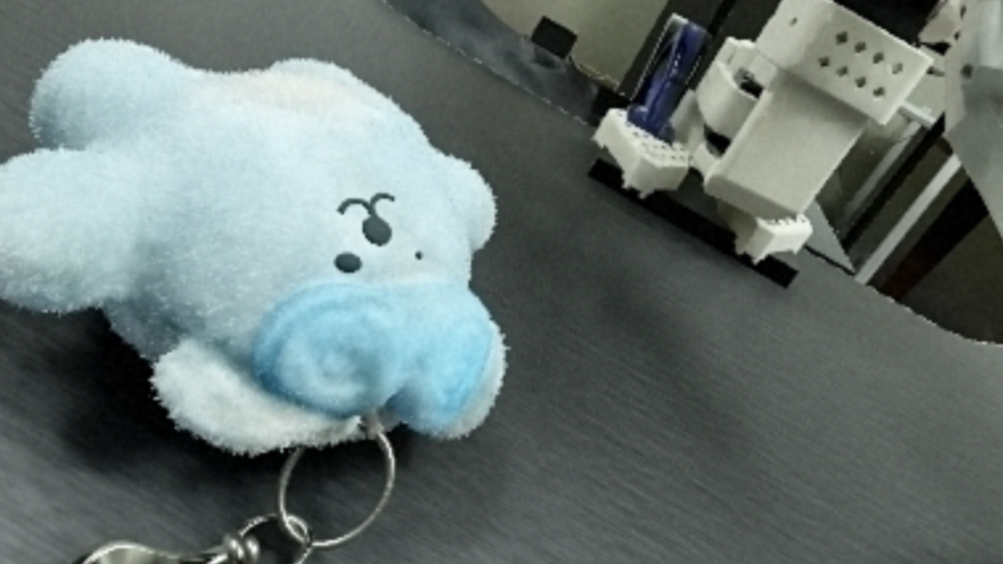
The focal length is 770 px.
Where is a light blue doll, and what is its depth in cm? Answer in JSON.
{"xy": [332, 300], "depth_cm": 11.3}
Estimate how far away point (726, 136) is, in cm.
32.6
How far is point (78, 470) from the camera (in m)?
0.11
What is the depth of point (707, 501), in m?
0.18
